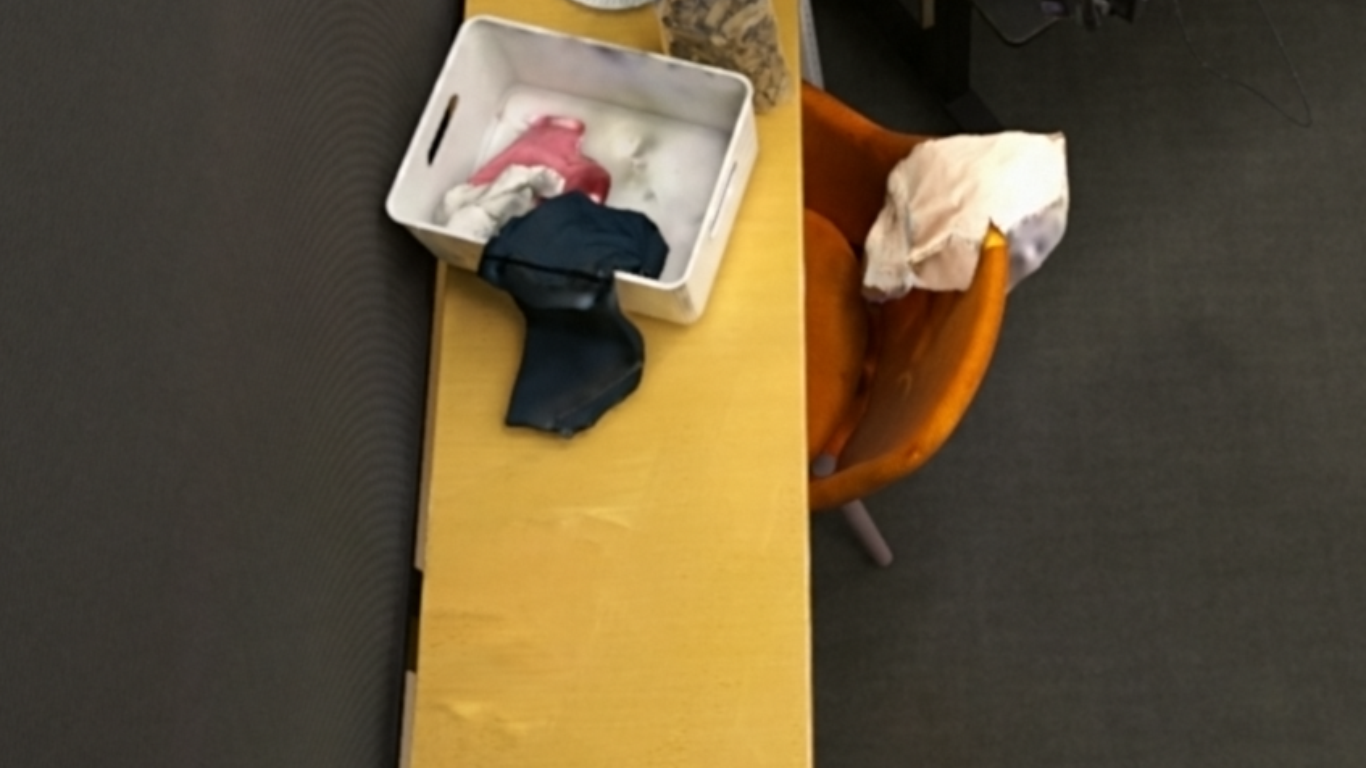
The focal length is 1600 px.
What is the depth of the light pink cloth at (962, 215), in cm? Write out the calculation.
True size ≈ 25.0 cm
Edge pixels: (877, 221), (1067, 209)
Apparent size = √((1067 − 877)² + (221 − 209)²) = 190 px
Distance from the camera = focal length × true size ÷ apparent size = 1600 × 25.0 ÷ 190 = 210.5 cm
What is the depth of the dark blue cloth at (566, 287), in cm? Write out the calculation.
True size ≈ 29.1 cm
Edge pixels: (535, 430), (587, 195)
Apparent size = √((587 − 535)² + (430 − 195)²) = 241 px
Distance from the camera = focal length × true size ÷ apparent size = 1600 × 29.1 ÷ 241 = 193.2 cm
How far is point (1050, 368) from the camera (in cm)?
272.1
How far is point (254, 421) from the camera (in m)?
1.552
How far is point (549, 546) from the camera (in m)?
1.895
